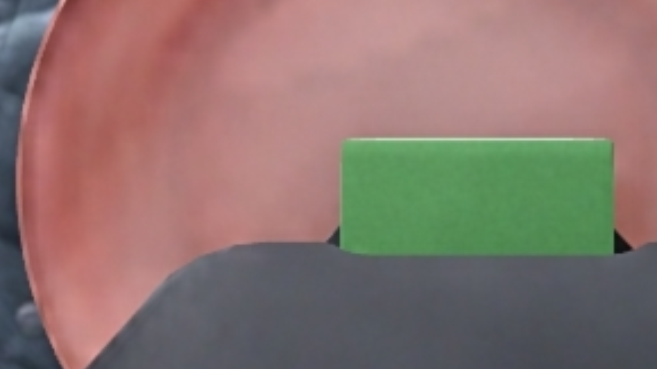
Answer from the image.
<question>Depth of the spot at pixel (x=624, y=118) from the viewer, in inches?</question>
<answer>Its depth is about 7.4 in.</answer>
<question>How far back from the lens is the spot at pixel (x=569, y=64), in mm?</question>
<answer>Maybe 189 mm.</answer>
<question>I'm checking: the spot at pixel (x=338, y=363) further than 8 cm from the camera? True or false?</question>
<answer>false</answer>
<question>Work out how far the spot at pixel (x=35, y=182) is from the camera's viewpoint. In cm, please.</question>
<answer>About 19.9 cm.</answer>
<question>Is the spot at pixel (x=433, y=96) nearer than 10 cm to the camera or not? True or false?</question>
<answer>false</answer>
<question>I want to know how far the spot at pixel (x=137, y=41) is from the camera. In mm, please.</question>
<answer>Roughly 205 mm.</answer>
